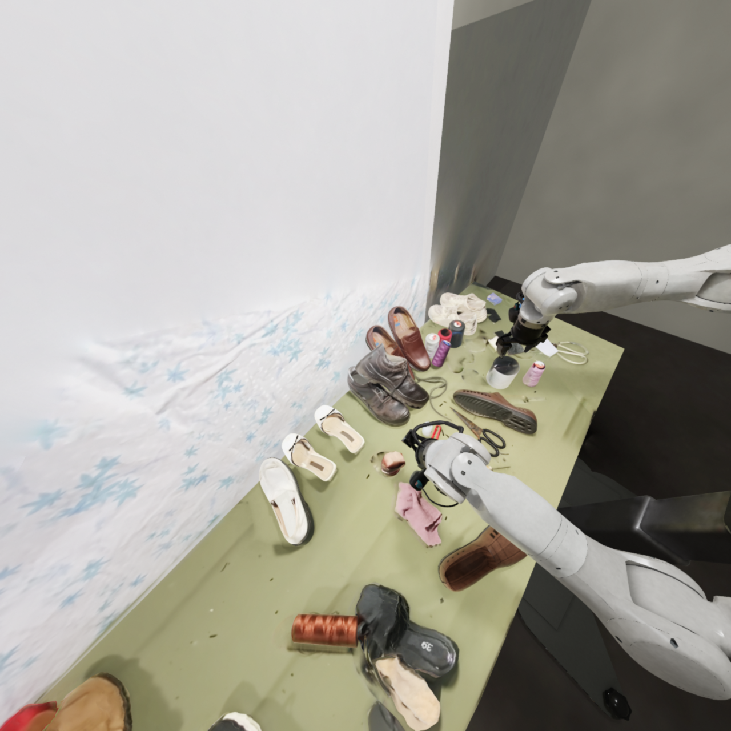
The white loafer at (x=300, y=529) appears at a camera distance of 68 centimetres.
The black slide sandal at (x=436, y=659) lies at roughly 55 centimetres from the camera.
Looking through the camera, pixel (x=565, y=669) is about 90 centimetres away.
